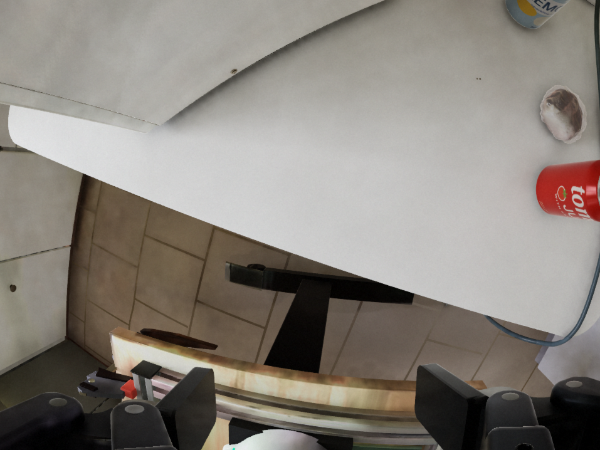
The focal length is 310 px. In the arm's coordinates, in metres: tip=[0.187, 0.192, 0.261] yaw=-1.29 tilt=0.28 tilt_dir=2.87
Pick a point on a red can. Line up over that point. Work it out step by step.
Red can: at (597, 184)
Going straight down, the gripper lands at: (337, 250)
Gap right in the image ≈ 0.266 m
Gap up in the image ≈ 0.086 m
Image right, in the arm's axes = (cos(yaw), sin(yaw)) = (cos(-1.29), sin(-1.29)) = (0.277, -0.961)
Image up, in the arm's axes = (-sin(yaw), cos(yaw)) = (0.961, 0.277)
Move = gap right × image right + gap up × image up = 0.266 × (0.277, -0.961) + 0.086 × (0.961, 0.277) = (0.156, -0.232) m
Target = tip + move = (0.187, 0.192) + (0.156, -0.232) = (0.343, -0.040) m
Length of the move = √(0.156² + (-0.232)²) = 0.280 m
Lined up before the move (within 0.02 m)? 0.280 ≥ 0.02, so no
